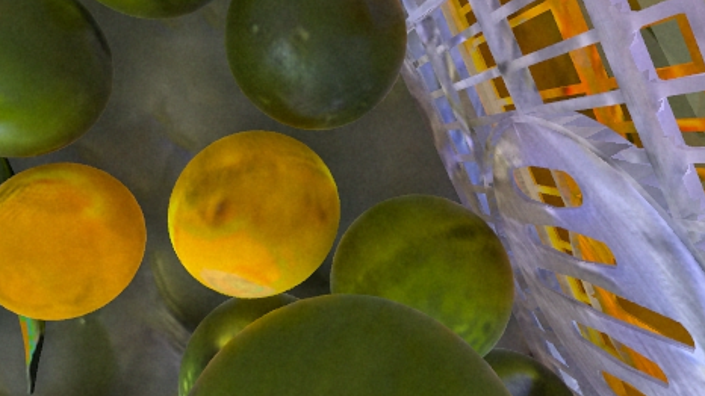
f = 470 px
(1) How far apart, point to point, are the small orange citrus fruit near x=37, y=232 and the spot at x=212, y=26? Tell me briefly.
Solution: approx 97 mm
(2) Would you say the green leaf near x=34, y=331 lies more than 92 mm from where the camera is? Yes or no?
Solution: Yes.
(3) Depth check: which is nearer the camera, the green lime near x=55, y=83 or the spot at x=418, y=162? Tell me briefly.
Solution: The green lime near x=55, y=83.
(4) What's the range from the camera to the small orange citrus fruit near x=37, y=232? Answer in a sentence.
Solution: The camera is 127 mm from the small orange citrus fruit near x=37, y=232.
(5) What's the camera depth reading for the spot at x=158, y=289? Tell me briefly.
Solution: Maybe 183 mm.
